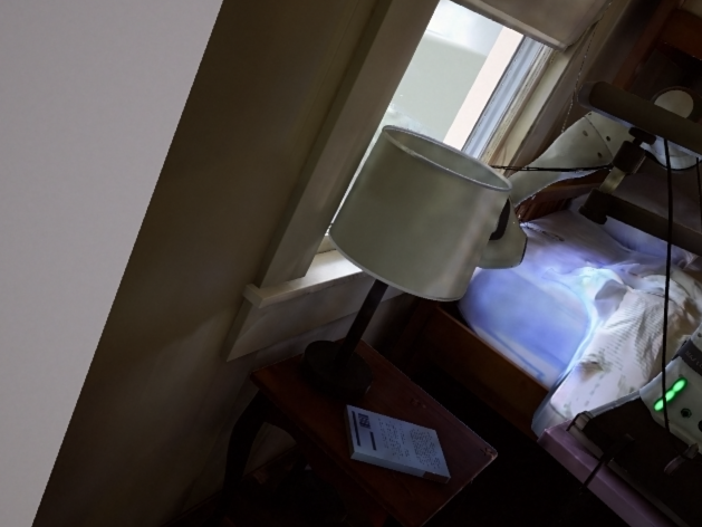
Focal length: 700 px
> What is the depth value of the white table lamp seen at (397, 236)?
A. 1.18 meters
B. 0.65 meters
A.
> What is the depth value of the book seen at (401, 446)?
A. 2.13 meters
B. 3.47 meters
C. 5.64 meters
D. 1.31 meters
D.
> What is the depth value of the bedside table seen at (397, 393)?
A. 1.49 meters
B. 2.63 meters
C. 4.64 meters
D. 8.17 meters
A.
